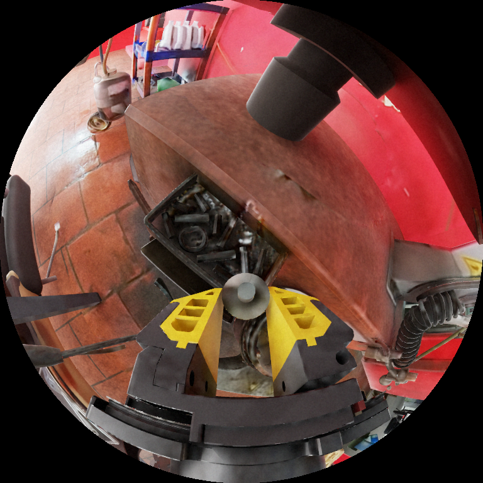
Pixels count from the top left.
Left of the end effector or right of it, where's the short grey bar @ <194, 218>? left
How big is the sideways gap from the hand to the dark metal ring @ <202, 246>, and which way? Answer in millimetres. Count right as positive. -41
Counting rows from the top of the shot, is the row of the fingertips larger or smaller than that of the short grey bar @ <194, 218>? larger
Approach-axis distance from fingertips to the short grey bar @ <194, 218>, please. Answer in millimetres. 73
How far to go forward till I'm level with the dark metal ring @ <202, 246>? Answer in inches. 2.4
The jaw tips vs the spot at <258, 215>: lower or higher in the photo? lower
